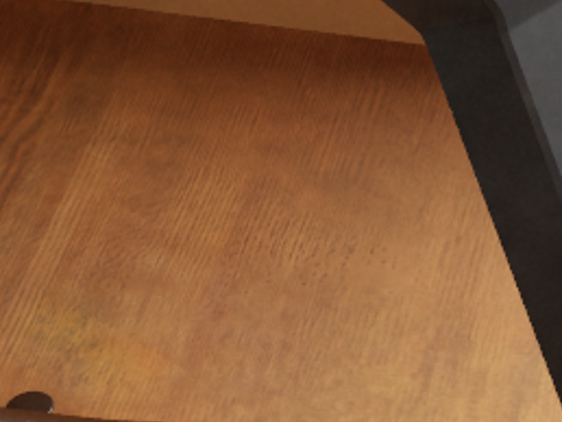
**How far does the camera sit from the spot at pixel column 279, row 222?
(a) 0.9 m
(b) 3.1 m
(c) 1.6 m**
(c)

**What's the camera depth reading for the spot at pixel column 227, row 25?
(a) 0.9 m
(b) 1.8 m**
(b)

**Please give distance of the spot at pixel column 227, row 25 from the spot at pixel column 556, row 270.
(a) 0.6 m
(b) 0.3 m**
(a)

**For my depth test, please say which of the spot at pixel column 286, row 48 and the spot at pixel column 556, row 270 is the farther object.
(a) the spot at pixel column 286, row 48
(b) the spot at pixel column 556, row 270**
(a)

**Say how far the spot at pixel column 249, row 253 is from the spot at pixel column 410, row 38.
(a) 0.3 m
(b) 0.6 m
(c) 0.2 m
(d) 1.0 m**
(c)

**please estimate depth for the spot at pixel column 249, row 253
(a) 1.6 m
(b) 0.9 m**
(a)

